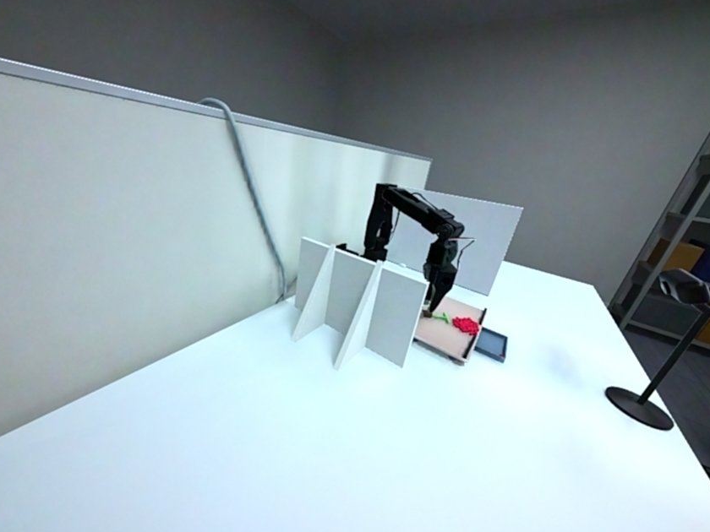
Relative to the camera, the blue-grey container at x=494, y=345 sits at a depth of 54.0 centimetres.
As the crow flies, point x=509, y=209 to the pale blue cable at x=264, y=220 is 58.1 centimetres.
The vector from the blue-grey container at x=494, y=345 to point x=379, y=303 has a length of 26.6 centimetres.
